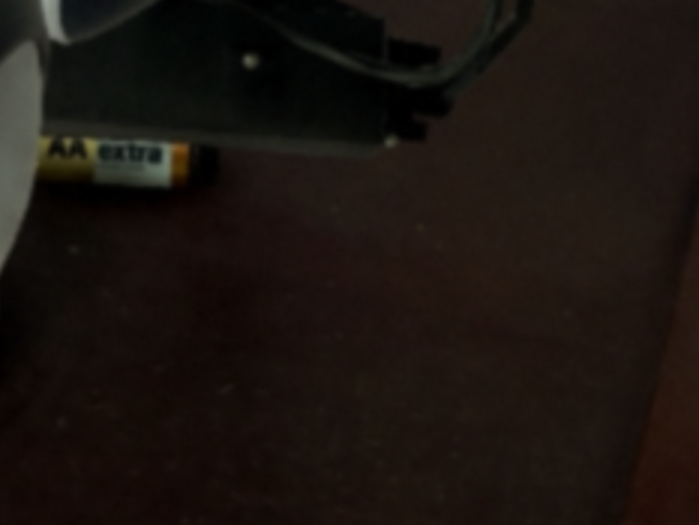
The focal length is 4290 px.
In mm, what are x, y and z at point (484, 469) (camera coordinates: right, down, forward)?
(42, 64, 1331)

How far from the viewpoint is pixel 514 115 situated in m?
1.404

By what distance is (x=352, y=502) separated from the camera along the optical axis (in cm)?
132.3

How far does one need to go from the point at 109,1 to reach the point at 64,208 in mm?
301

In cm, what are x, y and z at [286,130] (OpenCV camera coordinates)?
(-1.7, -3.6, 118.3)

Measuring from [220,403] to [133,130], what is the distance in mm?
172

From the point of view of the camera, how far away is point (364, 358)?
1.351 meters

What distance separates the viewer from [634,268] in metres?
1.374

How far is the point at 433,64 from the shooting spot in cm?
120.0

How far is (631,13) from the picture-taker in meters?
1.429

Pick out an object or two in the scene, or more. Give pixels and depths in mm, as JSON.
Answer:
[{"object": "battery", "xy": [70, 160], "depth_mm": 1371}]

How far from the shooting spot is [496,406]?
4.409 ft

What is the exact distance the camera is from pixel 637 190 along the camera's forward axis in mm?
1390
